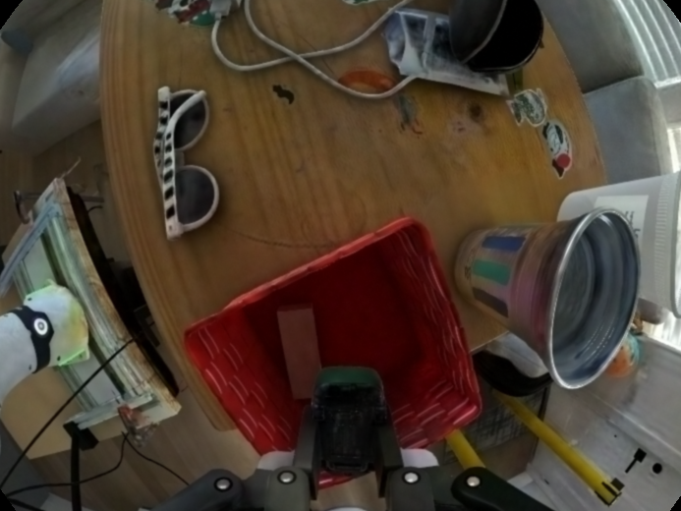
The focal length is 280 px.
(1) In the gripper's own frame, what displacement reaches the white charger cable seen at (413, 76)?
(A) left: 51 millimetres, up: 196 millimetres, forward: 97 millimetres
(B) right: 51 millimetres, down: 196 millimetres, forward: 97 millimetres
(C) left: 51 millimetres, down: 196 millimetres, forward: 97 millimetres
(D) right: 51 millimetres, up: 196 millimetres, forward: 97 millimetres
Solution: D
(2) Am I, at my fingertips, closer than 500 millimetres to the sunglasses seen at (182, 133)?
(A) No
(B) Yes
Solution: B
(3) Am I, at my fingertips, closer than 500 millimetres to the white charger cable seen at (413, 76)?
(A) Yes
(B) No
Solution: A
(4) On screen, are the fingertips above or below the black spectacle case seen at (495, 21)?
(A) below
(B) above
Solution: A
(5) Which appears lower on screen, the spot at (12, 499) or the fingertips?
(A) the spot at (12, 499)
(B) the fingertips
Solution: A
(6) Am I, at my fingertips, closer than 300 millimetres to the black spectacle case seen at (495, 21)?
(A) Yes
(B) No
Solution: A
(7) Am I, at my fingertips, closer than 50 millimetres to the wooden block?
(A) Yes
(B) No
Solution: B
